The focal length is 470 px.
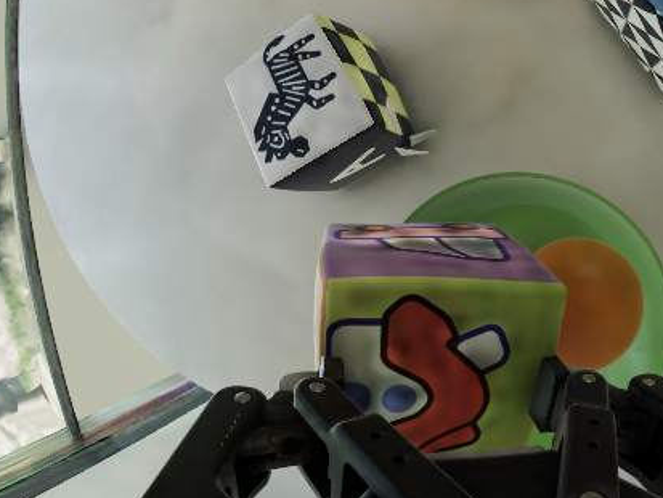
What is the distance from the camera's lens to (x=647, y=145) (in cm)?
22.7

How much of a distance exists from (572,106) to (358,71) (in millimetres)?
129

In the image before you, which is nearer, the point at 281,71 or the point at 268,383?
the point at 281,71

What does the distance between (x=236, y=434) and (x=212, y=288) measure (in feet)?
1.11

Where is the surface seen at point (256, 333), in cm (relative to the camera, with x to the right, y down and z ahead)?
(-6.6, 7.4, 40.7)

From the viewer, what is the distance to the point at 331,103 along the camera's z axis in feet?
0.78

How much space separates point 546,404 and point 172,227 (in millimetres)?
385

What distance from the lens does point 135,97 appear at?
1.426 ft

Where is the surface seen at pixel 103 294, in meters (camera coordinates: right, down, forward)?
(-0.280, 0.057, 0.530)

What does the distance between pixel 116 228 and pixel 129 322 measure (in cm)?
11.0

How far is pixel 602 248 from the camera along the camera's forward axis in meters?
0.20

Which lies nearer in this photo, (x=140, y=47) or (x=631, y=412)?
(x=631, y=412)

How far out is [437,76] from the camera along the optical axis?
0.934 feet

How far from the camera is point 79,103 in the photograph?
0.49 meters

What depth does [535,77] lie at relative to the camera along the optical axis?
0.25m

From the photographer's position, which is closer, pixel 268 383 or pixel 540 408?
pixel 540 408

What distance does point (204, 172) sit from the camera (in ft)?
1.32
